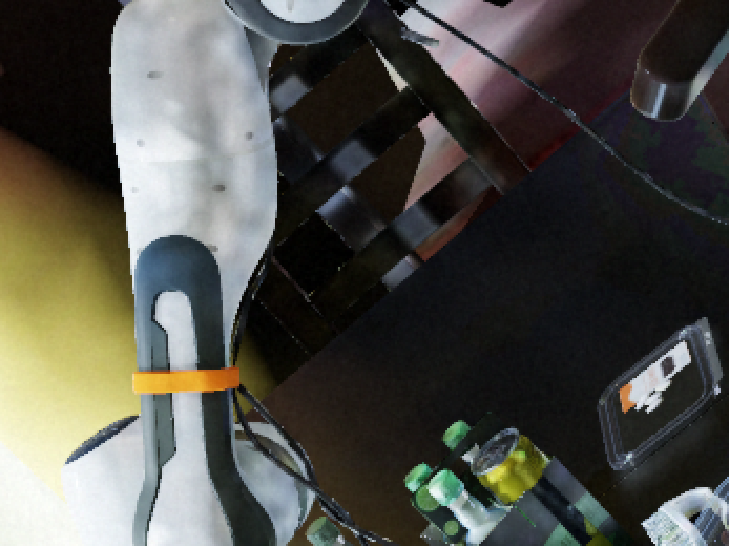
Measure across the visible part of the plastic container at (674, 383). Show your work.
Actual size ≈ 13.7 cm
Edges: (603, 439), (716, 351)
Apparent size = √((716 − 603)² + (439 − 351)²) = 143 px
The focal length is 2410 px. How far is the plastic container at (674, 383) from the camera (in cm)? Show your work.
Depth = focal length × actual size ÷ apparent size = 2410 × 13.7 ÷ 143 = 230.9 cm
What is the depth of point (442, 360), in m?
2.777
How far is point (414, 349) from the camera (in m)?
2.867
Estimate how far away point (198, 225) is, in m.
1.646
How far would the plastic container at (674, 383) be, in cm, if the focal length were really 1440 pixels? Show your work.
Depth = focal length × actual size ÷ apparent size = 1440 × 13.7 ÷ 143 = 138.0 cm
